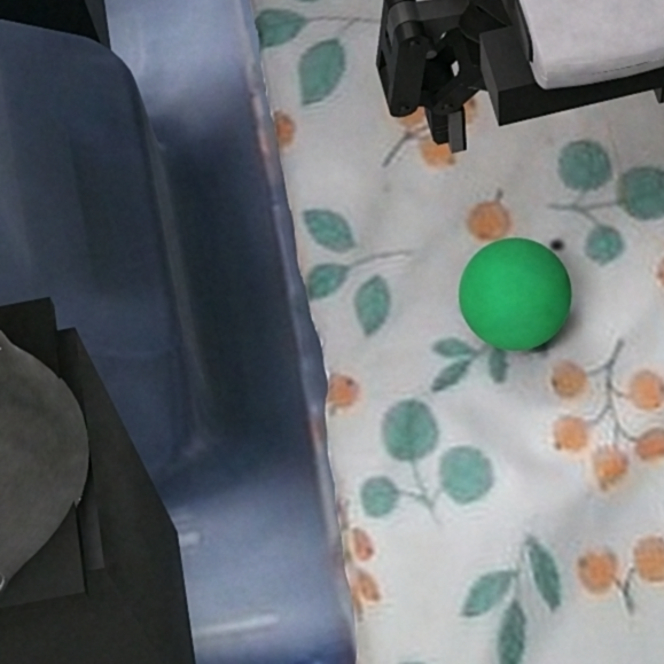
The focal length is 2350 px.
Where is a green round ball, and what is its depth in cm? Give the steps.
Position in the image: (505, 294)
Edge pixels: (458, 294), (572, 294)
Span in pixels = 572 - 458 = 114 px
Actual span ≈ 6.0 cm
Distance = focal length · actual span / span in pixels = 2350 · 6.0 / 114 = 123.7 cm
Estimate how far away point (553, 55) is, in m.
0.807
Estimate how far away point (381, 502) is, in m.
1.238
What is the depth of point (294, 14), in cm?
137.0
